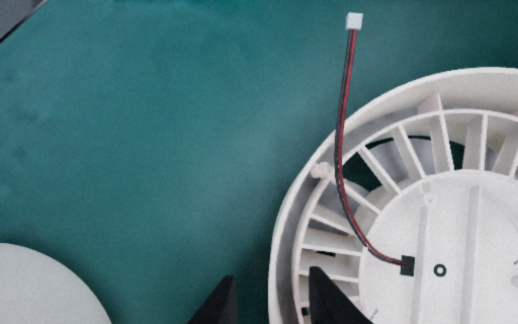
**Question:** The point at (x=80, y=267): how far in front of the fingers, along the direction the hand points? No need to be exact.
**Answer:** 5 centimetres

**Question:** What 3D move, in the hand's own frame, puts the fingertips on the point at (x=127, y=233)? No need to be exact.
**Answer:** Left 7 centimetres / down 2 centimetres / forward 6 centimetres

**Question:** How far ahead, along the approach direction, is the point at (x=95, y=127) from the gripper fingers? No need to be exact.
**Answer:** 8 centimetres

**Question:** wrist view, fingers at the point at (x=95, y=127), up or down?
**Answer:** Up

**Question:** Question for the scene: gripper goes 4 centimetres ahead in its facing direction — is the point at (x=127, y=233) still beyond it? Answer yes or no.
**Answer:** Yes

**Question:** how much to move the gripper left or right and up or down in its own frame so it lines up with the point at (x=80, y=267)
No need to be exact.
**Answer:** Left 9 centimetres / down 4 centimetres

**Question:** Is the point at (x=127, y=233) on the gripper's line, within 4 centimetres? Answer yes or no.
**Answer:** No

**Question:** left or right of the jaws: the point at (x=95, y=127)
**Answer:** Left

